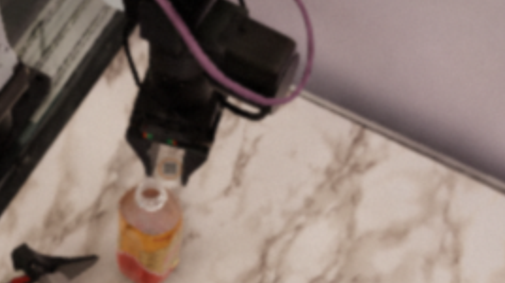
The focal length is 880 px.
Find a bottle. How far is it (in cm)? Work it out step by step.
Position in the image: (144, 263)
Opposite edges: (117, 229), (182, 234)
Size in pixels = sqrt((182 - 117)^2 + (234 - 229)^2) = 65 px
True size: about 7.0 cm
Distance from the camera = focal length * true size / size in pixels = 880 * 7.0 / 65 = 94.8 cm
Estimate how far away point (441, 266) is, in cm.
111.5
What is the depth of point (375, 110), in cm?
125.0
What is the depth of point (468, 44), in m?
1.067
